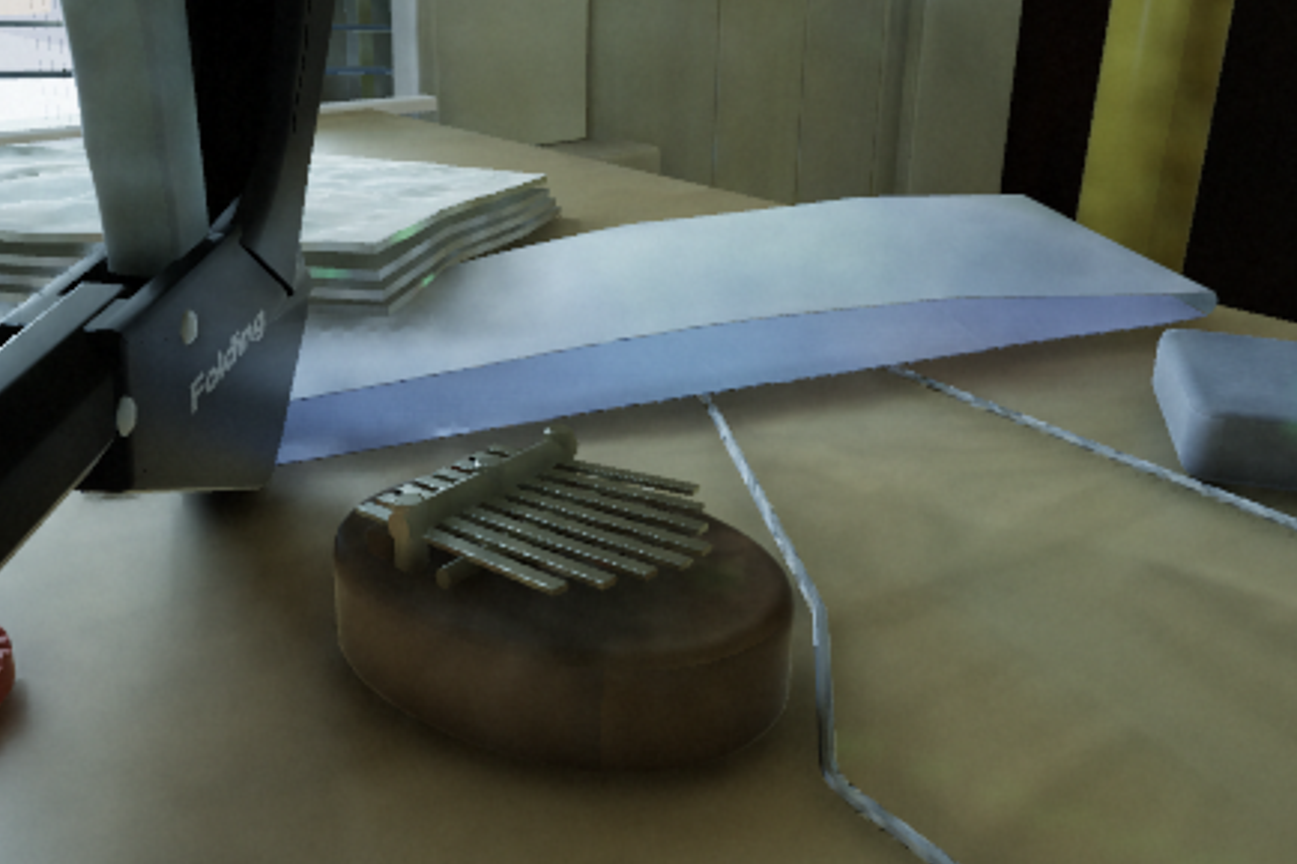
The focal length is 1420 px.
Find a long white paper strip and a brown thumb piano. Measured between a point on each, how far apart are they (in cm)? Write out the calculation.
Long white paper strip: pixel (515, 294), depth ≈ 33.2 cm
Brown thumb piano: pixel (694, 650), depth ≈ 17.8 cm
Offset across the image ≈ 7.0 cm
Depth offset = 33.2 − 17.8 = 15.4 cm
Distance = √(offset across the image² + depth offset²) = √(7.0² + 15.4²) = 16.9 cm
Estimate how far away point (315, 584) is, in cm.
22.8
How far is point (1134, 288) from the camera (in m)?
0.355
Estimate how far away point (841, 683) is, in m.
0.205
